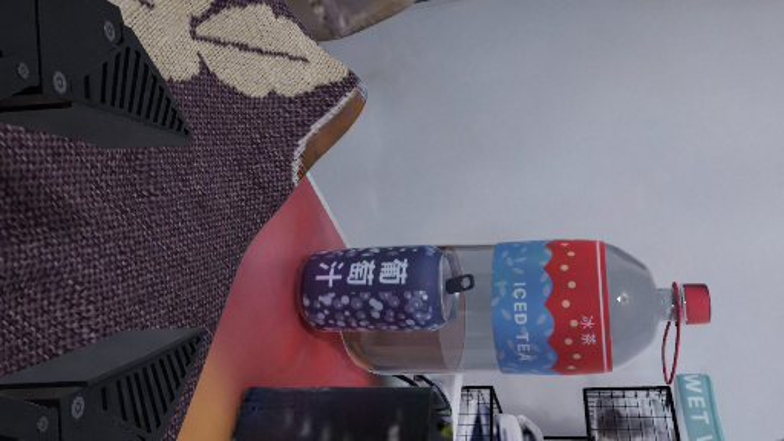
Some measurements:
Q1. What's the approach-axis offset to the purple drink can from the fingertips? I need it in inches. No need to be exact.
A1. ~9 in

Q2. how far ahead along the gripper direction is the large drink bottle @ (604, 299)
I need it in inches. No need to be exact.
A2. ~11 in

Q3. tool tip to pixel (521, 276), in tool frame
I need it in inches. No need to be exact.
A3. right: 6 in, then down: 2 in, then forward: 11 in

Q4. Sideways, where's the purple drink can compared to the fingertips? I need it in inches. No need to be exact.
A4. right: 3 in

